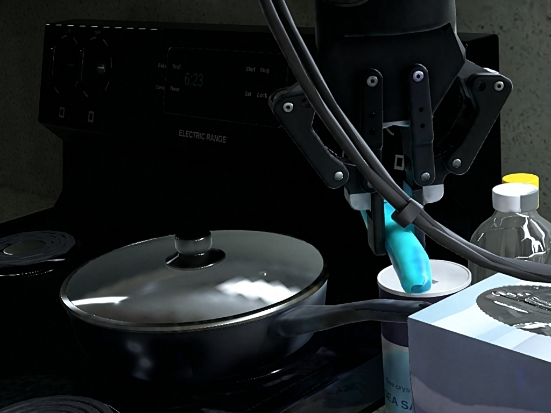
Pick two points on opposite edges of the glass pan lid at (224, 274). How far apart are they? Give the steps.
Actual span ≈ 26.9 cm
Edges: (59, 297), (330, 261)
Span in the image = √((330 − 59)² + (297 − 261)²) = 273 px
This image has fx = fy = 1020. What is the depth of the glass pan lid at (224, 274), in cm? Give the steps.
Distance from the camera = focal length × actual span ÷ span in the image = 1020 × 26.9 ÷ 273 = 100.5 cm
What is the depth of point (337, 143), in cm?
113.8
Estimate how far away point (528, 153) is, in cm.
112.0
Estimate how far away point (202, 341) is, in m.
0.918
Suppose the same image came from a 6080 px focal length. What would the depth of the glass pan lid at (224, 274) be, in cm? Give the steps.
Distance from the camera = focal length × actual span ÷ span in the image = 6080 × 26.9 ÷ 273 = 599.1 cm
